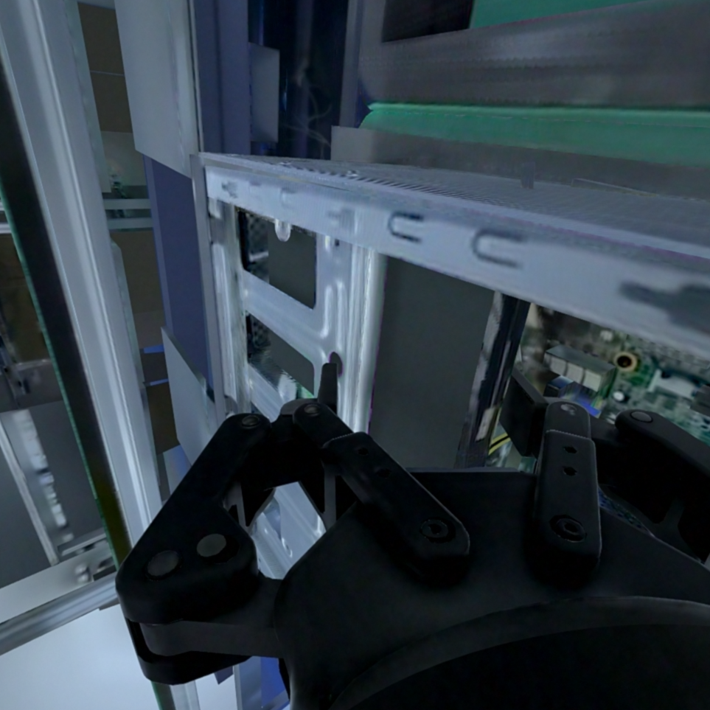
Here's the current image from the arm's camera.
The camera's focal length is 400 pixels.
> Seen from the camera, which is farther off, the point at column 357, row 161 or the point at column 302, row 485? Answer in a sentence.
The point at column 357, row 161 is further.
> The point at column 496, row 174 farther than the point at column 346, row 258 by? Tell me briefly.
Roughly 4.1 inches.
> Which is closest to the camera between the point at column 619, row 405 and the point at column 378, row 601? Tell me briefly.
Closer: the point at column 378, row 601
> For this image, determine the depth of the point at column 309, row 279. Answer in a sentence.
It's about 7.9 inches away.
